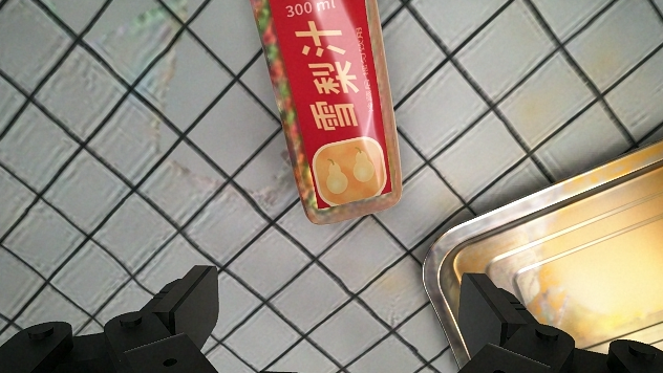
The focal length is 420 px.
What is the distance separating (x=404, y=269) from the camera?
0.900 feet

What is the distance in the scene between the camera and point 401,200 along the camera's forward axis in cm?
26.0

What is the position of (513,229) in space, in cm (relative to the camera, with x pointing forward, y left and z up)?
(26.4, -11.5, -2.8)

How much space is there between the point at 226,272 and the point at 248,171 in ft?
0.234

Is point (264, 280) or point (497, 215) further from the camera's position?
point (264, 280)

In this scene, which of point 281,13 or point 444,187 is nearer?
point 281,13

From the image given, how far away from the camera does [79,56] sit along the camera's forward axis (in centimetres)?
23.5

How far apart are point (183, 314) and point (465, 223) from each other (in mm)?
179

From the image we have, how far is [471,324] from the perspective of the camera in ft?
0.434

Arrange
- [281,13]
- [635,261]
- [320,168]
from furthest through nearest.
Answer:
[635,261]
[320,168]
[281,13]

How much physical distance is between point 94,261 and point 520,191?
27.7cm

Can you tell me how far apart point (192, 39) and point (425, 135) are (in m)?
0.143

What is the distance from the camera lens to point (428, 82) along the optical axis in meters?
0.236

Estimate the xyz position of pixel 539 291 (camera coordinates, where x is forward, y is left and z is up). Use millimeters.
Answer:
(277, -138, -70)

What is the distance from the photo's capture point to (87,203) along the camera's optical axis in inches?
10.36

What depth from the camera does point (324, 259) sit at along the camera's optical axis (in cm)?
27.3

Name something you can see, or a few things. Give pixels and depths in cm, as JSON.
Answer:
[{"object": "bottle", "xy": [319, 118], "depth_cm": 20.3}]

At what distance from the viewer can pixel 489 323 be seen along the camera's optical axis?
4.58 inches
